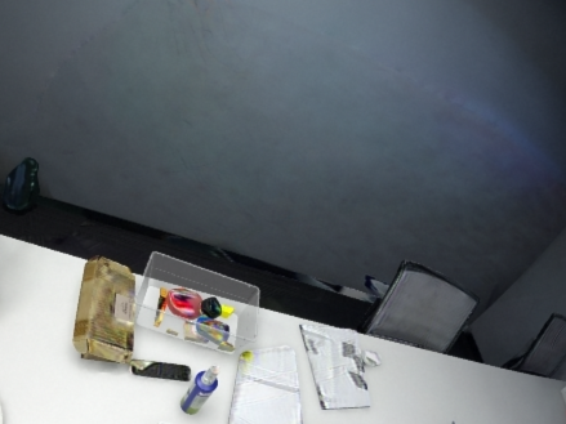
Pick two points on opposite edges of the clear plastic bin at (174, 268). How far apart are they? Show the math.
Real size: about 32.8 cm
Edges: (139, 285), (257, 325)
Size in pixels = sqrt((257 - 139)^2 + (325 - 285)^2) = 125 px
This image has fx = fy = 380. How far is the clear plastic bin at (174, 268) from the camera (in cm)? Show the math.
Depth = focal length * real size / size in pixels = 380 * 32.8 / 125 = 99.7 cm
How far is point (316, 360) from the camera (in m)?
1.126
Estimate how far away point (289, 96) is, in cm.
172.7
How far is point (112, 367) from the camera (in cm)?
87.3
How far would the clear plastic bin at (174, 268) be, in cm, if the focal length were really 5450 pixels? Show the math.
Depth = focal length * real size / size in pixels = 5450 * 32.8 / 125 = 1430.1 cm
